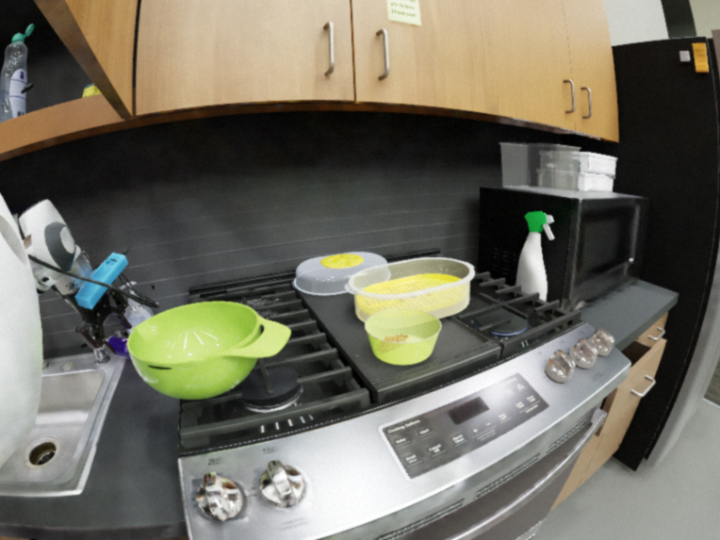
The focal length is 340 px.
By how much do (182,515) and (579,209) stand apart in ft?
3.136

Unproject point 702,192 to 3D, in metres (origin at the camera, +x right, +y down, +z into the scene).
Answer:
(1.124, -0.253, 0.709)

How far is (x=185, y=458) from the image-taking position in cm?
33.0

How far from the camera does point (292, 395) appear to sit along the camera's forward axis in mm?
483

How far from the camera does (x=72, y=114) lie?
402 millimetres

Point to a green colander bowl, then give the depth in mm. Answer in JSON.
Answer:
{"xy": [186, 357], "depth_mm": 475}

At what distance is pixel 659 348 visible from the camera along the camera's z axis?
2.142ft

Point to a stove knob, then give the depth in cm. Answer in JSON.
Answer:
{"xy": [275, 484], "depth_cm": 29.1}

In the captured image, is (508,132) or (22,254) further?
(508,132)

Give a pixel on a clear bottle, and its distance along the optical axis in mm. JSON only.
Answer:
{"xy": [12, 98], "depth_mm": 368}

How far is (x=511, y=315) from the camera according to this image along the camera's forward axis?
70.0cm

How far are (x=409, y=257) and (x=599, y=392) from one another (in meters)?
0.673

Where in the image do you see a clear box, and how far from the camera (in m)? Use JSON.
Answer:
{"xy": [522, 171], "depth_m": 0.882}

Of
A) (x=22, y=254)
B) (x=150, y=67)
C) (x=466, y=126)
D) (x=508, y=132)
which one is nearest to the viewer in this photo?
(x=22, y=254)

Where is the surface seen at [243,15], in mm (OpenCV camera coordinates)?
(-202, -442, 461)

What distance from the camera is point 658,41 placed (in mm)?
680

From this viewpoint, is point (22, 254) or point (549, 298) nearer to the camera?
point (22, 254)

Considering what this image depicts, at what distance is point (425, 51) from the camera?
60.8 cm

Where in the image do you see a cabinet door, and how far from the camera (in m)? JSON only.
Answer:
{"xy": [531, 96], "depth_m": 0.749}

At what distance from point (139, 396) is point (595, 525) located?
5.160 ft

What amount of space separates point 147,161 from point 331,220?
20.34 inches

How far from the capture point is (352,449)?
37.4cm
